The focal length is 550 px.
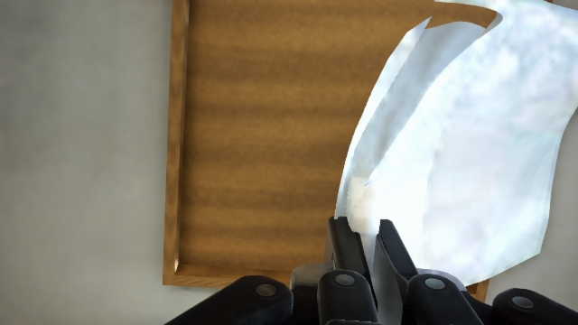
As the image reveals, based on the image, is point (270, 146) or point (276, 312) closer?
point (276, 312)

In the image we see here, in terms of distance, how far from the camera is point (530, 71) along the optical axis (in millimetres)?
319

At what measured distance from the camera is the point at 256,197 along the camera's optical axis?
38.1 cm

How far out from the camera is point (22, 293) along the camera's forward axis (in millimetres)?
403

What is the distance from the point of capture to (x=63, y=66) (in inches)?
14.05

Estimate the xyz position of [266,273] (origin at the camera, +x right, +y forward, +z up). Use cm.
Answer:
(-1.6, 39.1, -8.0)

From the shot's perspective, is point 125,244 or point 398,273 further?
point 125,244

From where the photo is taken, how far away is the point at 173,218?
365 mm

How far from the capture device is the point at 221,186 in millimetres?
378

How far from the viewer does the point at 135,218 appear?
390 millimetres

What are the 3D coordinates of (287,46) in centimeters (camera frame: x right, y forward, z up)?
(-0.1, 35.2, 7.5)

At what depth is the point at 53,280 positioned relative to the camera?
0.401 m

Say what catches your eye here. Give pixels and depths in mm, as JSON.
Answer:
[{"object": "wooden tray wall", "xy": [169, 264], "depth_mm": 374}]

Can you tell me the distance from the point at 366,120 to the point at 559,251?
1.075ft

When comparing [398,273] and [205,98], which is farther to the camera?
[205,98]

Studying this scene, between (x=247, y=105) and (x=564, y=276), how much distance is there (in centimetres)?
27.7

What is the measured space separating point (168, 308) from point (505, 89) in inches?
11.05

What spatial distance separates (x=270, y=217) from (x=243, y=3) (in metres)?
0.146
